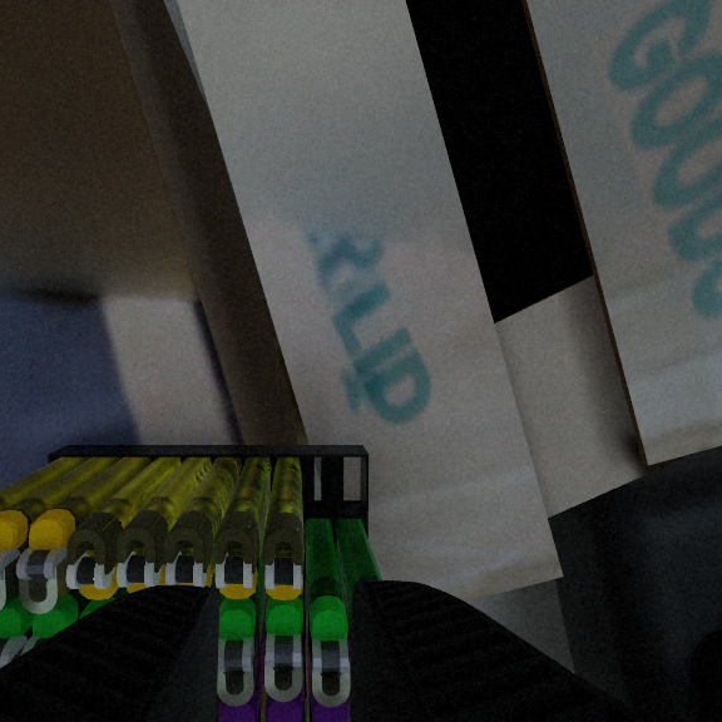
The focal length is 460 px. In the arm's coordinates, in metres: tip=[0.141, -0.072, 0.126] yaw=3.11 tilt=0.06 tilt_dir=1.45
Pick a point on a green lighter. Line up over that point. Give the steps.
Green lighter: pixel (331, 621)
Going straight down, the gripper lands at: (288, 546)
Offset right in the picture ≈ 0.012 m
Offset up in the picture ≈ -0.019 m
Picture right, in the arm's axes = (cos(yaw), sin(yaw)) = (cos(3.11), sin(3.11)) = (-1.000, 0.032)
Picture up, in the arm's axes = (-sin(yaw), cos(yaw)) = (-0.032, -1.000)
Move = offset right × picture right + offset up × picture up = 0.012 × (-1.000, 0.032) + (-0.019) × (-0.032, -1.000) = (-0.011, 0.019) m
Target = tip + move = (0.141, -0.072) + (-0.011, 0.019) = (0.130, -0.053) m
Length of the move = √((-0.011)² + 0.019²) = 0.022 m
Lined up before moving (within 0.02 m)? 0.022 ≥ 0.02, so no
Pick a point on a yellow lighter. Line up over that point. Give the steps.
Yellow lighter: pixel (228, 568)
Going straight down, the gripper lands at: (288, 546)
Offset right in the picture ≈ -0.014 m
Offset up in the picture ≈ -0.003 m
Picture right, in the arm's axes = (cos(yaw), sin(yaw)) = (cos(3.11), sin(3.11)) = (-1.000, 0.032)
Picture up, in the arm's axes = (-sin(yaw), cos(yaw)) = (-0.032, -1.000)
Move = offset right × picture right + offset up × picture up = -0.014 × (-1.000, 0.032) + (-0.003) × (-0.032, -1.000) = (0.014, 0.003) m
Target = tip + move = (0.141, -0.072) + (0.014, 0.003) = (0.155, -0.069) m
Length of the move = √(0.014² + 0.003²) = 0.014 m
Lined up before moving (within 0.02 m)? 0.014 < 0.02, so yes
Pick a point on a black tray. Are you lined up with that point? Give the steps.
Black tray: pixel (326, 507)
Going straight down, the gripper lands at: (288, 546)
Offset right in the picture ≈ 0.014 m
Offset up in the picture ≈ -0.015 m (measured parallel to the ground, though from here the point appears above the landing spot)
Picture right, in the arm's axes = (cos(yaw), sin(yaw)) = (cos(3.11), sin(3.11)) = (-1.000, 0.032)
Picture up, in the arm's axes = (-sin(yaw), cos(yaw)) = (-0.032, -1.000)
Move = offset right × picture right + offset up × picture up = 0.014 × (-1.000, 0.032) + (-0.015) × (-0.032, -1.000) = (-0.014, 0.015) m
Target = tip + move = (0.141, -0.072) + (-0.014, 0.015) = (0.127, -0.057) m
Length of the move = √((-0.014)² + 0.015²) = 0.021 m
Lined up (within 0.02 m)? 0.021 ≥ 0.02, so no
